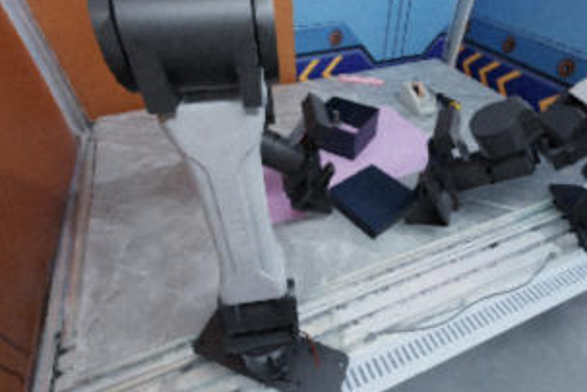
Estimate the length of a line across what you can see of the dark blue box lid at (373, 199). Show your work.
Actual span ≈ 12.8 cm
Endpoints: (349, 178), (398, 220)
Span in pixels = √((398 − 349)² + (220 − 178)²) = 65 px
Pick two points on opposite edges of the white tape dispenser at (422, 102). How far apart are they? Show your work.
Actual span ≈ 12.2 cm
Endpoints: (402, 85), (435, 113)
Span in pixels = √((435 − 402)² + (113 − 85)²) = 43 px
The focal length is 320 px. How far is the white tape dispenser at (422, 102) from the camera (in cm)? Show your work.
Distance from the camera = focal length × actual span ÷ span in pixels = 320 × 12.2 ÷ 43 = 90.8 cm
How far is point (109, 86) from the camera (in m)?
0.835
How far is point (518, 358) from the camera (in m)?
0.425
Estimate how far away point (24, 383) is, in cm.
42.8
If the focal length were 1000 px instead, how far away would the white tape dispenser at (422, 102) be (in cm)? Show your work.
Distance from the camera = focal length × actual span ÷ span in pixels = 1000 × 12.2 ÷ 43 = 283.7 cm
